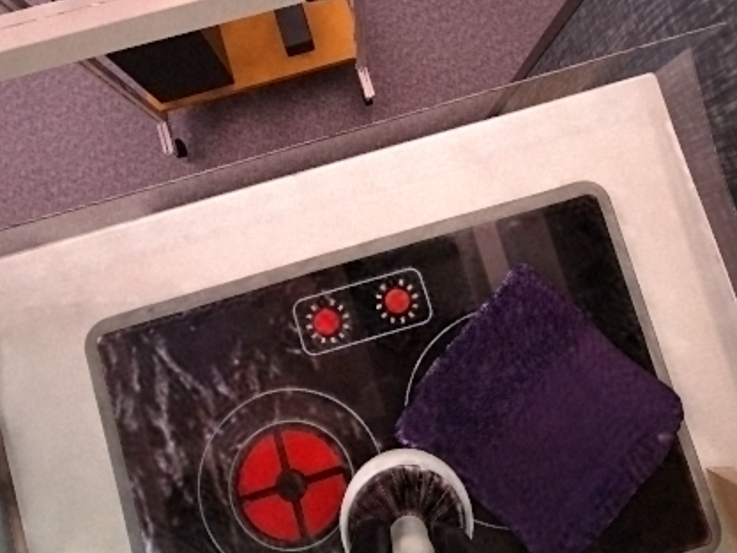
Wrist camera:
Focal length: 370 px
> Any idea how far the purple towel at (571, 407) is from the spot at pixel (736, 78), in inches? Just the number.
9.4
> Any idea how far the spot at pixel (582, 333) is from the spot at pixel (251, 50), in inches? Just the number.
33.2
> Any idea how far the spot at pixel (402, 384) is from the spot at pixel (161, 177), in inches? Just the number.
34.0
> Any idea how far the spot at pixel (460, 202) is from the spot at pixel (7, 371), in inches? Just the number.
9.7
> More than 17 in between the camera and the purple towel at (571, 407)?
No.
> So how far away from us is the spot at pixel (161, 177) in this picture, in inches? Just the number.
33.1
> Which has the lower depth value, the spot at pixel (582, 333) or the spot at pixel (736, 78)?
spot at pixel (582, 333)
> For my depth test, please say which of the spot at pixel (251, 50) and the spot at pixel (460, 202) is the farther object.
spot at pixel (251, 50)
